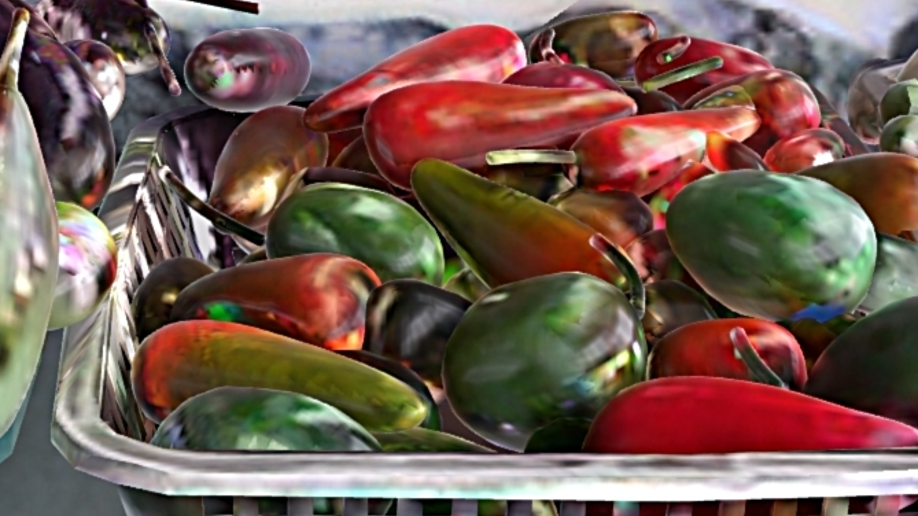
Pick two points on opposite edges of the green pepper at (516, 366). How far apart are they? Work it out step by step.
Actual size ~ 6.1 cm
Opposite edges: (447, 399), (635, 311)
Size in pixels = sqrt((635 - 447)**2 + (399 - 311)**2) = 208 px
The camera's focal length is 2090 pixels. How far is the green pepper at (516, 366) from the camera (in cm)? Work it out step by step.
Distance = focal length * actual size / size in pixels = 2090 * 6.1 / 208 = 61.3 cm
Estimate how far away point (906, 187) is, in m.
0.688
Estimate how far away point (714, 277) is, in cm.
64.2
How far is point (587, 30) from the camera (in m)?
0.820
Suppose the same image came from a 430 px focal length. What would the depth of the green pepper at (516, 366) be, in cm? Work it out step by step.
Distance = focal length * actual size / size in pixels = 430 * 6.1 / 208 = 12.6 cm
